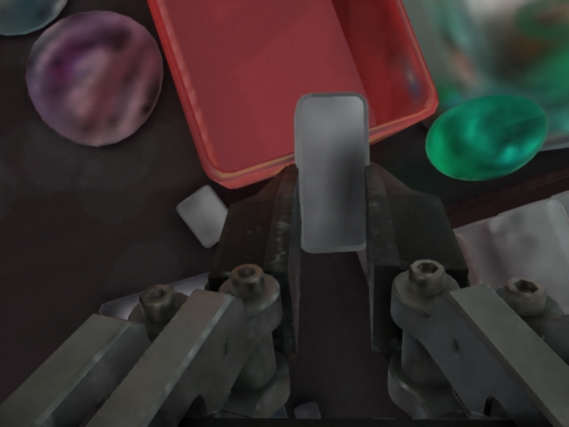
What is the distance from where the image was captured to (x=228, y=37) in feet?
0.747

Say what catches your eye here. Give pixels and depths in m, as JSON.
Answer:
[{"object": "small grey block", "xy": [202, 214], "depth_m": 0.211}, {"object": "purple coaster", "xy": [107, 66], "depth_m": 0.223}]

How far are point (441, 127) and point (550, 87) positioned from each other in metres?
0.041

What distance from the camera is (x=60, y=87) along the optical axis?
0.723 ft

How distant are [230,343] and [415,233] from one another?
4.3 cm

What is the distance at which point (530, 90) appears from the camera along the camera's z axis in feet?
0.597

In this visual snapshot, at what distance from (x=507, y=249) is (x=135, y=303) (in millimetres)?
138

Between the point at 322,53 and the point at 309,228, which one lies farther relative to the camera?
the point at 322,53

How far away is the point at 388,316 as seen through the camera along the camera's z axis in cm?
8.7

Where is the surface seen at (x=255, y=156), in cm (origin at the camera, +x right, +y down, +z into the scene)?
(-1.3, -2.5, 22.2)

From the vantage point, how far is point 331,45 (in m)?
0.231

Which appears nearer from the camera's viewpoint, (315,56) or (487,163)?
(487,163)

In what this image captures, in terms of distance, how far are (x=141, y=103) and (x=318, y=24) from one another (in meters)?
0.088

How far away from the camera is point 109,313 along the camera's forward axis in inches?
7.61

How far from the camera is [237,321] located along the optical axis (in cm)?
6.7

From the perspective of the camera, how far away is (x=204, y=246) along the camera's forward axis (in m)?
0.211

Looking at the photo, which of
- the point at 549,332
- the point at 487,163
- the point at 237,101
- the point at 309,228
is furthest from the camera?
the point at 237,101

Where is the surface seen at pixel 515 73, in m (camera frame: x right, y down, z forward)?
(0.083, -0.050, 0.180)
